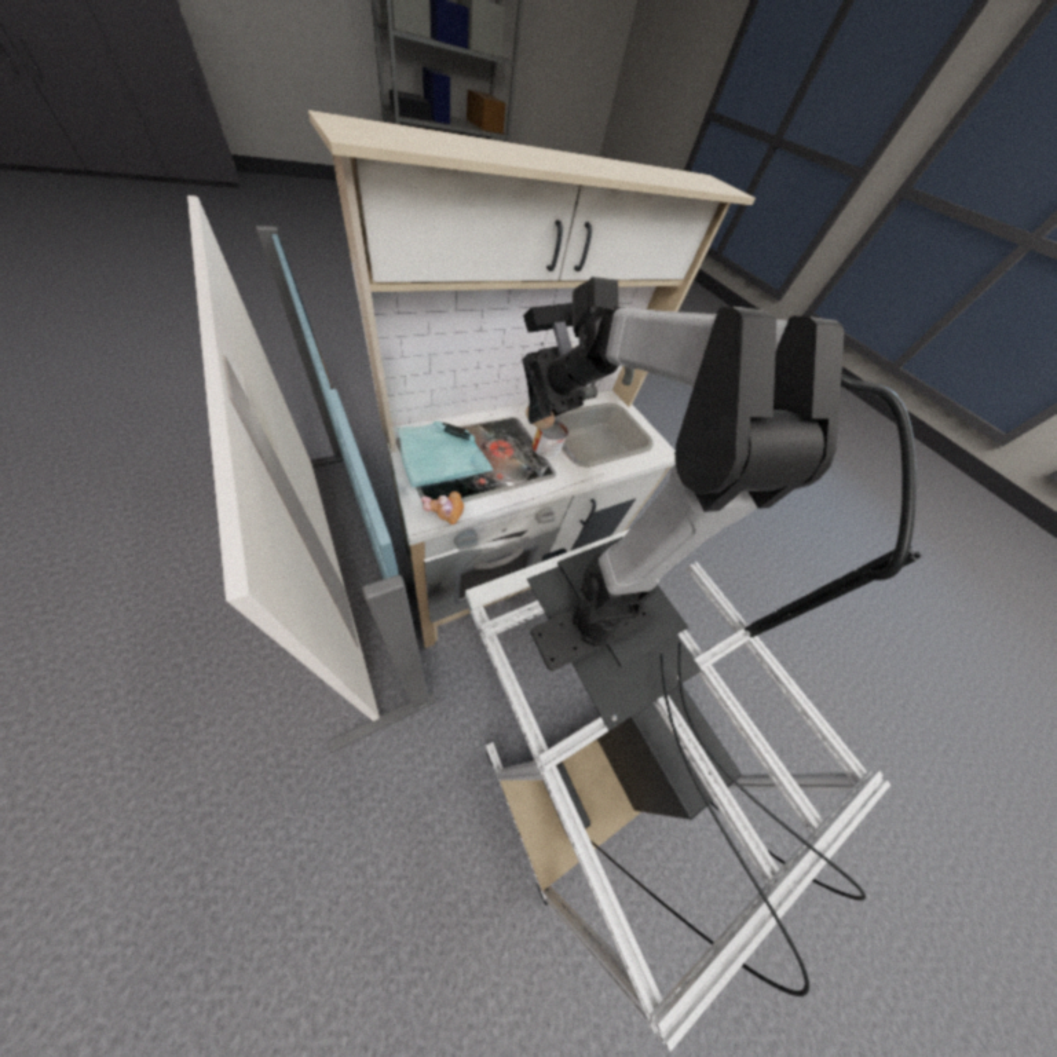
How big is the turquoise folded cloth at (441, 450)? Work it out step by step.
True size ≈ 14.4 cm
Endpoints: (401, 458), (475, 444)
Size in the image = √((475 - 401)² + (458 - 444)²) = 75 px
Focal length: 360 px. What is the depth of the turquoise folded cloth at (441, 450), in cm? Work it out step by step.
Distance from the camera = focal length × true size / size in the image = 360 × 14.4 / 75 = 69.1 cm
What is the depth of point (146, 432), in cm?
138.1
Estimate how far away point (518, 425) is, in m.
0.813
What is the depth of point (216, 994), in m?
0.690
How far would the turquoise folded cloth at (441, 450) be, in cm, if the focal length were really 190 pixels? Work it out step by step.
Distance from the camera = focal length × true size / size in the image = 190 × 14.4 / 75 = 36.5 cm
